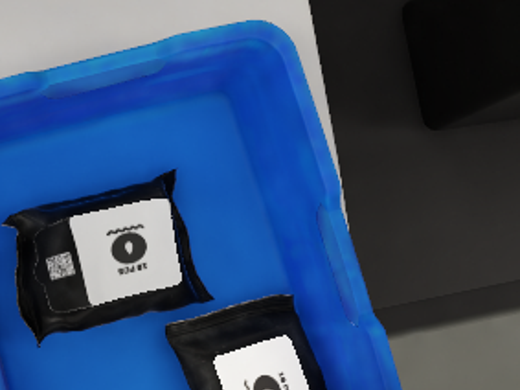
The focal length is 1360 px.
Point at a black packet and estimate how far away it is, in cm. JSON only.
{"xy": [96, 280], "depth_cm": 81.2}
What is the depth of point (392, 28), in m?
1.519
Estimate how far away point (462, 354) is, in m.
1.752
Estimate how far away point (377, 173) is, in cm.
147.9
